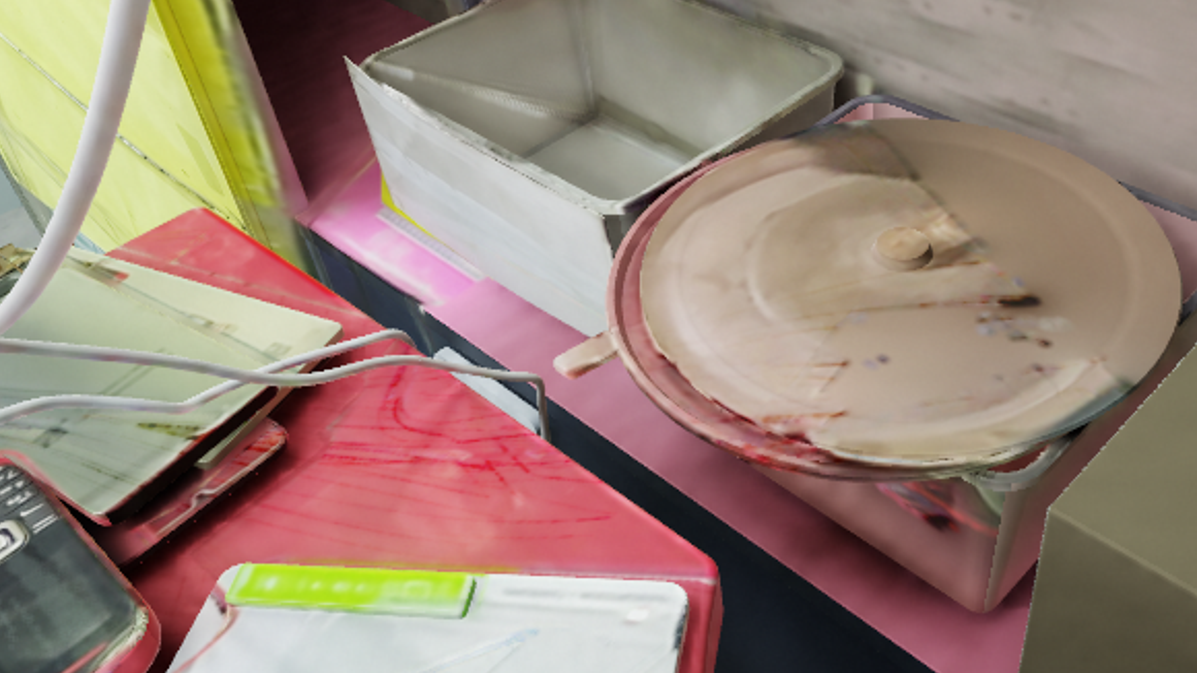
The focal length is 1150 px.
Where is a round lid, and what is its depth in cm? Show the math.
Position in the image: (902, 223)
Edge pixels: (639, 289), (1182, 289)
Size in pixels = 1182 - 639 = 543 px
True size ≈ 22.0 cm
Depth = focal length * true size / size in pixels = 1150 * 22.0 / 543 = 46.6 cm
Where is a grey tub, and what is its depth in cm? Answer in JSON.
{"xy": [562, 83], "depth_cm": 77.6}
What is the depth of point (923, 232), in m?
0.498
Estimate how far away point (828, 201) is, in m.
0.522
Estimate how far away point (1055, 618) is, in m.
0.395
